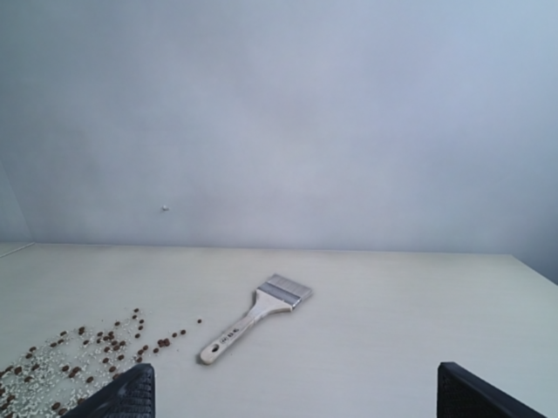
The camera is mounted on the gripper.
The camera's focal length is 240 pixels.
How far is the fingertip position from the paint brush at (268, 293)? Reply in plain English. -> roughly 408 mm
Would moving the gripper 160 mm in its pointing direction leave it still before the spot at pixel (364, 305)? -> yes
Give the along-axis distance from the fingertip plane to the spot at pixel (410, 352). Reply in plain English. -> 261 mm ahead.
